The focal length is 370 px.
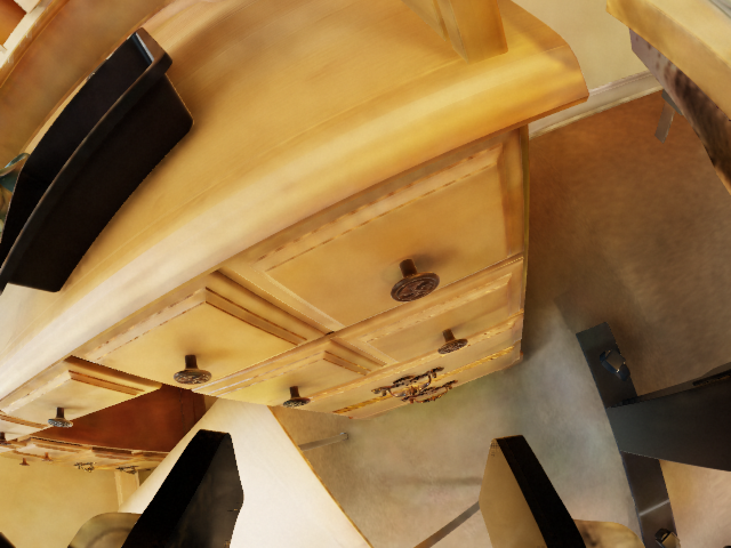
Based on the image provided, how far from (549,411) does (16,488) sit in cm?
144.0

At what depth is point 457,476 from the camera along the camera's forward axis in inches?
29.02

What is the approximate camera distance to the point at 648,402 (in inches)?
15.44

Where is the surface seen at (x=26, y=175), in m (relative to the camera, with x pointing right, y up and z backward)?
(-0.303, 0.088, -0.227)

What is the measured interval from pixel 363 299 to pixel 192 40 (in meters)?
0.290

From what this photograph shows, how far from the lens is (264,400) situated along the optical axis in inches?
16.87

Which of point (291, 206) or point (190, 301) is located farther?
point (190, 301)

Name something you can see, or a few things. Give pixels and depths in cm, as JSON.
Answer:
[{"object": "black container", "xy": [137, 130], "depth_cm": 16.1}]

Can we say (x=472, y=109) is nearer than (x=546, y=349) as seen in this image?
Yes

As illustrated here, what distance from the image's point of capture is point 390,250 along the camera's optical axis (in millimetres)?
216

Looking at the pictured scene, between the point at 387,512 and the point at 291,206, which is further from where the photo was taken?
the point at 387,512

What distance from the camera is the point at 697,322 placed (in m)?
0.640

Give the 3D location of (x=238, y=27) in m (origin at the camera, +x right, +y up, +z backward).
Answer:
(-0.102, 0.197, -0.241)

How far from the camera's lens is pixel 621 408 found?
1.688 feet

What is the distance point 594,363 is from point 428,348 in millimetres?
499

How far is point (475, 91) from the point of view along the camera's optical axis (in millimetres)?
129

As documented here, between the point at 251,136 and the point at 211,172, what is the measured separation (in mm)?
26

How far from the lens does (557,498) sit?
0.163 ft
